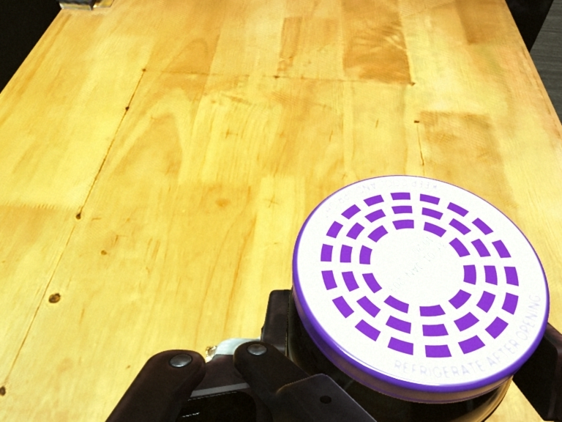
Q: Need the camera-distance difference: the spot at pixel (62,412) minus the spot at pixel (357,254).
A: The spot at pixel (62,412) sits deeper in the scene than the spot at pixel (357,254), by 177 mm.
Q: does the spot at pixel (273,363) sit further than 60 mm away from the lens
A: Yes.
Q: From the camera, how far is the spot at pixel (312,382)?
A: Along the camera's viewing axis, the spot at pixel (312,382) is 94 mm out.
Q: depth from camera for the spot at pixel (143,152)
A: The spot at pixel (143,152) appears at a camera distance of 449 mm.
Q: What's the range from the camera to the spot at pixel (396,94)?
A: Relative to the camera, the spot at pixel (396,94) sits at a depth of 510 mm.
